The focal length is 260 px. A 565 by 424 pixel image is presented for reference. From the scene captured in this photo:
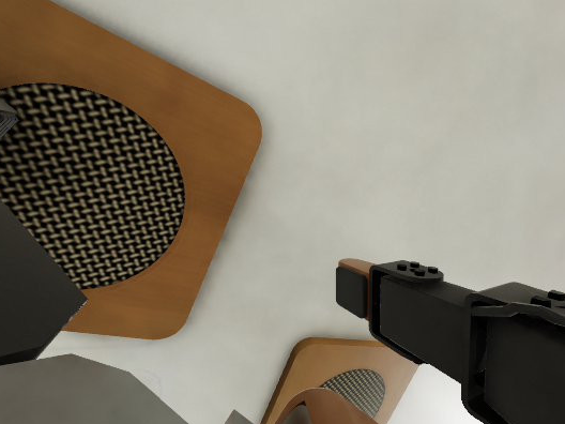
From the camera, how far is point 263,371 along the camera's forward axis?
207 millimetres

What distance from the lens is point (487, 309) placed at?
0.08 m

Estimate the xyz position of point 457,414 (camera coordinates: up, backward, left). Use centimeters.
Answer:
(-26.5, -36.3, -22.6)

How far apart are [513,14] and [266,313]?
0.27m

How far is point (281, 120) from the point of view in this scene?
0.485 ft

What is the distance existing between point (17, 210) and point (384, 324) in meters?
0.17

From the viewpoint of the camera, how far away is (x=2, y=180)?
10.2 centimetres

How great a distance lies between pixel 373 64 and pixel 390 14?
0.03 meters

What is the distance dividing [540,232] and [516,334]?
291mm

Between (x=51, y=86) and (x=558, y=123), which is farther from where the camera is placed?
(x=558, y=123)

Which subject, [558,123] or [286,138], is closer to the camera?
[286,138]

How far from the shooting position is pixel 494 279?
288mm

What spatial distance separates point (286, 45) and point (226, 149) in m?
0.06

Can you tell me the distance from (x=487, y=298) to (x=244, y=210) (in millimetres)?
116

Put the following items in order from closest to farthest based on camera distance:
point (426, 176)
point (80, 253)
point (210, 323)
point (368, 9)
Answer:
point (80, 253) < point (368, 9) < point (210, 323) < point (426, 176)

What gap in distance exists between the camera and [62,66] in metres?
0.10

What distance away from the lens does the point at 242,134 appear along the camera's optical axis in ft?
0.44

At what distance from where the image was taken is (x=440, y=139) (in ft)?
0.65

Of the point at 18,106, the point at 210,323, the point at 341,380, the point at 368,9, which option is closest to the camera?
the point at 18,106

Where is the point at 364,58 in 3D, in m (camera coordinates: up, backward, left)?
(0.092, -0.155, -0.048)

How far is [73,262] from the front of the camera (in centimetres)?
12.3

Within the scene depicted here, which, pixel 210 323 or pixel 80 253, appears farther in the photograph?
pixel 210 323

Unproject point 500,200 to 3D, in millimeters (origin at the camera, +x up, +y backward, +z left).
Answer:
(11, -248, -195)
